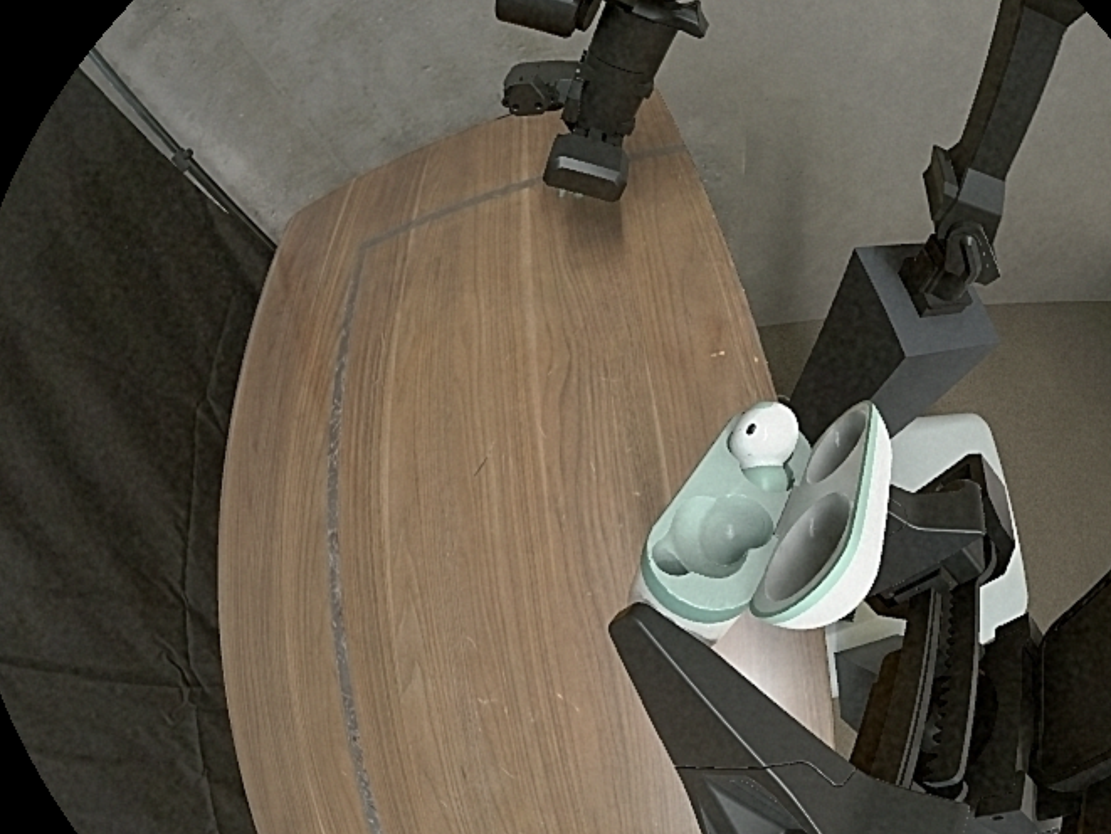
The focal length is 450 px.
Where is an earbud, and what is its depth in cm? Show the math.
Position in the image: (775, 424)
Edge pixels: (754, 484), (772, 402)
Size in the image = sqrt((772 - 754)^2 + (484 - 402)^2) = 84 px
True size: about 1.7 cm
Depth = focal length * true size / size in the image = 450 * 1.7 / 84 = 9.1 cm
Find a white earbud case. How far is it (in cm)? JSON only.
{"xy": [740, 533], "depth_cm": 8.8}
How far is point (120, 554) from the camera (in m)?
0.32
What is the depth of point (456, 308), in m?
0.48
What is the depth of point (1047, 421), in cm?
104.3
